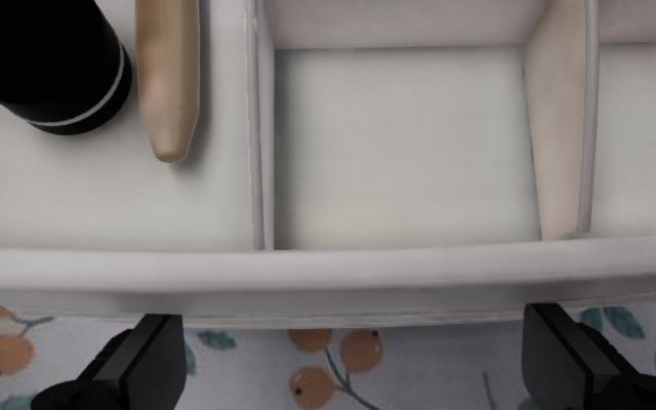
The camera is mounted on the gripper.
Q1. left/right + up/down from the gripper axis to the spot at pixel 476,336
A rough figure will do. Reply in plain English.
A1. The in-plane displacement from the gripper axis to the spot at pixel 476,336 amounts to 0.07 m right and 0.07 m down.

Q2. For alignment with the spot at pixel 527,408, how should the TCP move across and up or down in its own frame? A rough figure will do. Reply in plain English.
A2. The gripper should go 0.09 m right and 0.10 m down.

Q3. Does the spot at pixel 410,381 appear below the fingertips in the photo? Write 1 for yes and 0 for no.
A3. 1.

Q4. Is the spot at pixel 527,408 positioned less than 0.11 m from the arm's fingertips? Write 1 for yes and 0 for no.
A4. 0

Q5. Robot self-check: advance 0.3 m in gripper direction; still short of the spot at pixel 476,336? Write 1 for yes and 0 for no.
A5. 0

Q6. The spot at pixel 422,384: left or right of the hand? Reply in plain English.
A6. Right for the spot at pixel 422,384.

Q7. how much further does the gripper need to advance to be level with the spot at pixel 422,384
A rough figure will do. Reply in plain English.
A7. About 0.13 m along the axis.

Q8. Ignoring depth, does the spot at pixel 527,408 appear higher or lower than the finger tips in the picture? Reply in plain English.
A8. In the picture, the spot at pixel 527,408 appears lower than the finger tips.

